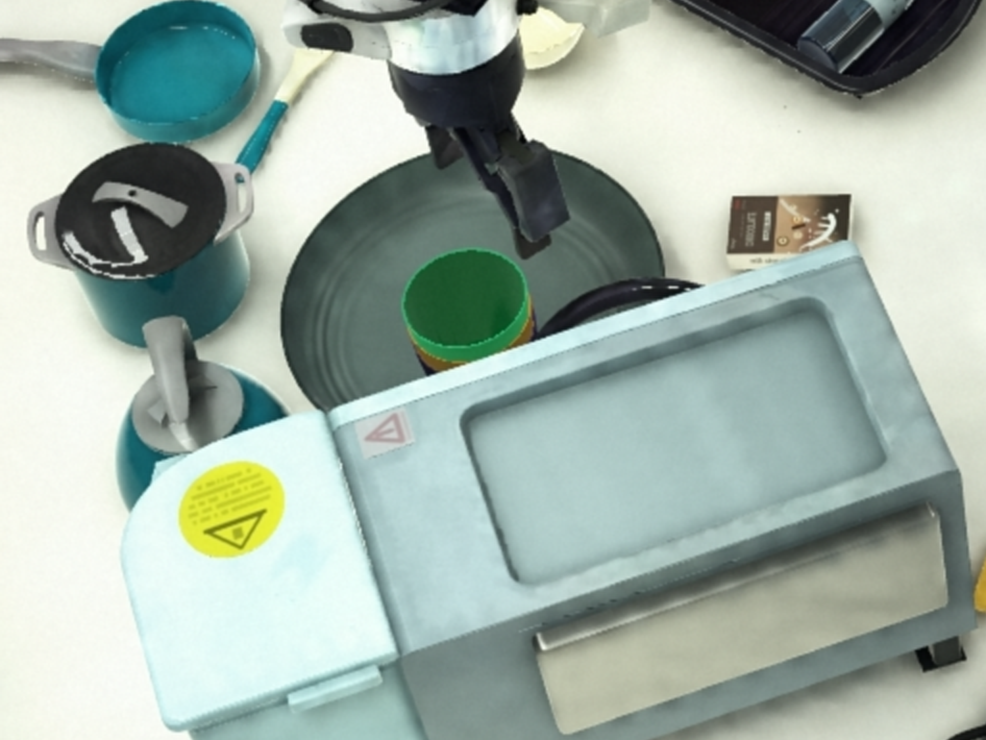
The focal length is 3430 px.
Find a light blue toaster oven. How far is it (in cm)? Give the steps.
Location: (300, 683)
Endpoints: (150, 679), (937, 423)
Size in the image = √((937 − 150)² + (679 − 423)²) = 828 px
Physical size ≈ 45.2 cm
Depth = focal length × physical size / size in the image = 3430 × 45.2 / 828 = 187.2 cm
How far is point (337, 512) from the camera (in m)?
1.904
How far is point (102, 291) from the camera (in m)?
2.202
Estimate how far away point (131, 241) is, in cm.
219.2
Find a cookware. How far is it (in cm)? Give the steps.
Location: (158, 208)
Endpoints: (61, 251), (218, 173)
Size in the image = √((218 − 61)² + (251 − 173)²) = 175 px
Physical size ≈ 11.3 cm
Depth = focal length × physical size / size in the image = 3430 × 11.3 / 175 = 221.5 cm
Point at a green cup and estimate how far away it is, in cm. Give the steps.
Location: (471, 291)
Endpoints: (402, 304), (528, 304)
Size in the image = 528 − 402 = 126 px
Physical size ≈ 8.0 cm
Depth = focal length × physical size / size in the image = 3430 × 8.0 / 126 = 217.8 cm
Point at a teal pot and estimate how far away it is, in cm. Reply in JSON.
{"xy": [227, 277], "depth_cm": 223.1}
